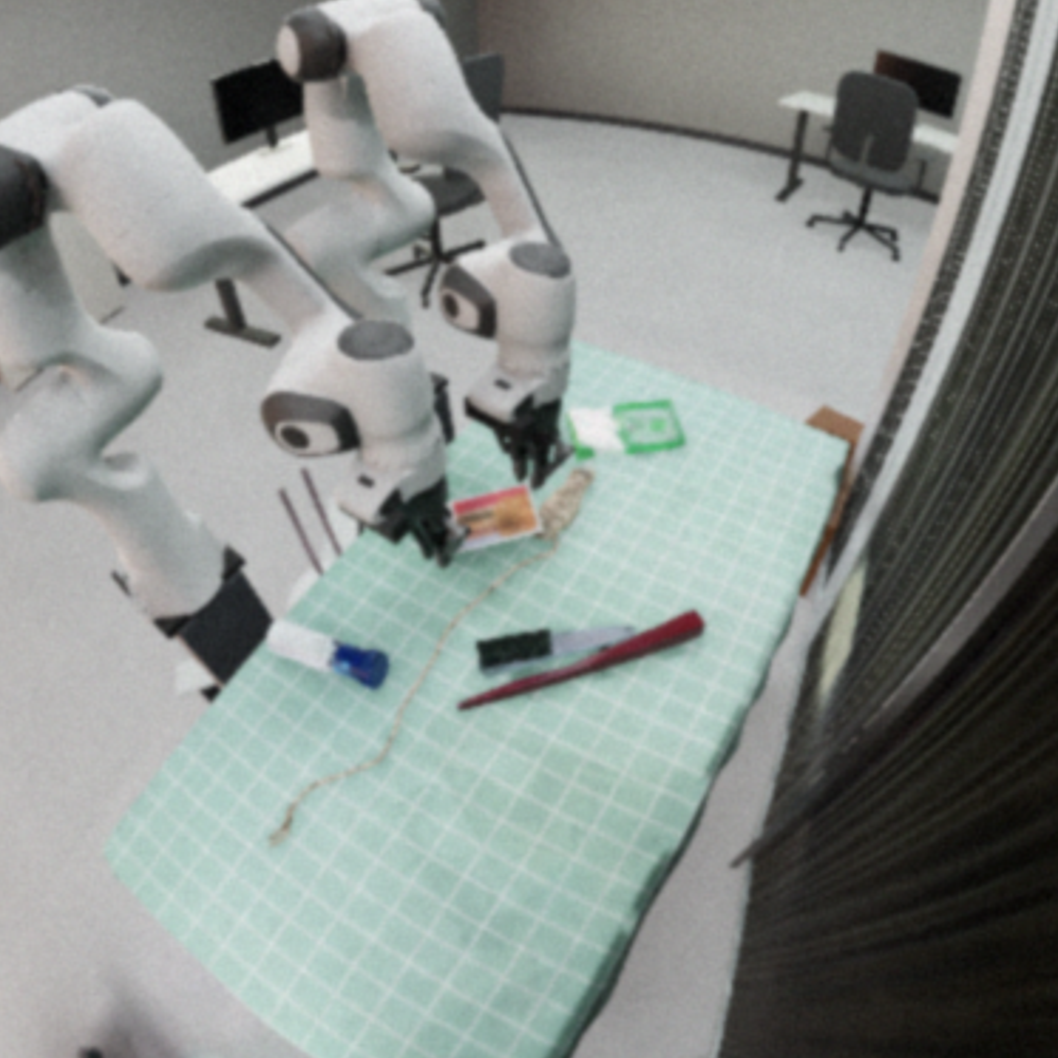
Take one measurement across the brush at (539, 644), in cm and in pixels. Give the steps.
True size: about 17.5 cm
Opposite edges: (479, 660), (613, 626)
Size in pixels = sqrt((613 - 479)^2 + (660 - 626)^2) = 138 px
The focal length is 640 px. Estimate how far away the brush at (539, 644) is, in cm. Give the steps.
Depth = focal length * true size / size in pixels = 640 * 17.5 / 138 = 81.2 cm
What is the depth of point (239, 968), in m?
0.51
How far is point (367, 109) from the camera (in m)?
0.67
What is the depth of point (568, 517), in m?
0.90
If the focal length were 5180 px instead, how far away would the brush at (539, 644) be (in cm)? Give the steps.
Depth = focal length * true size / size in pixels = 5180 * 17.5 / 138 = 656.9 cm
